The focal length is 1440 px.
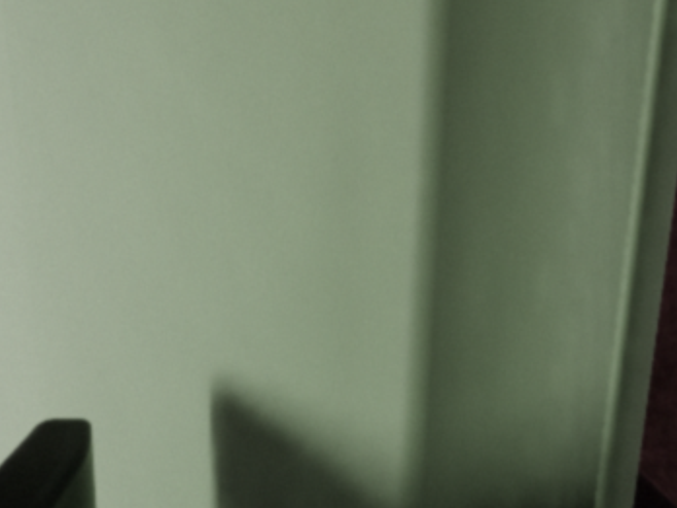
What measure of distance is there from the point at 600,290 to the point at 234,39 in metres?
0.040

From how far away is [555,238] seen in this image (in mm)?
95

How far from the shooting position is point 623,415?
97 millimetres

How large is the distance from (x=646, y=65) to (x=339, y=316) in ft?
0.103

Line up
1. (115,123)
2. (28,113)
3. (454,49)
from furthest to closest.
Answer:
1. (28,113)
2. (115,123)
3. (454,49)

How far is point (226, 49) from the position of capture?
0.121 meters

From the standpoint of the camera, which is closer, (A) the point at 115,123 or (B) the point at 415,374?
(B) the point at 415,374

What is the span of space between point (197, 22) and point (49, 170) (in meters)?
0.069

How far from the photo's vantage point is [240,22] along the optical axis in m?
0.117

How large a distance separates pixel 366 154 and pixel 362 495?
1.09 inches

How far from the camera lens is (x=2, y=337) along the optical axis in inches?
9.66

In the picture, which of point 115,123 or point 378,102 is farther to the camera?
point 115,123

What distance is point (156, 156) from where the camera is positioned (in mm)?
145

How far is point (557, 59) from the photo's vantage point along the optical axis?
0.296 feet

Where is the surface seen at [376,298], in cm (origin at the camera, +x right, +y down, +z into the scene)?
(0.3, 0.3, 10.3)

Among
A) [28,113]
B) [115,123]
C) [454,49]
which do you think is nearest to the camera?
[454,49]

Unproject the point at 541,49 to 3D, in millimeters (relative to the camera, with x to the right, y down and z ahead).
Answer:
(13, -13, 90)

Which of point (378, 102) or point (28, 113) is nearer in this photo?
point (378, 102)

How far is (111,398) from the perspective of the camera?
0.592 feet

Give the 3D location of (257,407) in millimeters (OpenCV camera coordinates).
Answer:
(-7, 14, 130)

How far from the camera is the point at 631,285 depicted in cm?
9.3
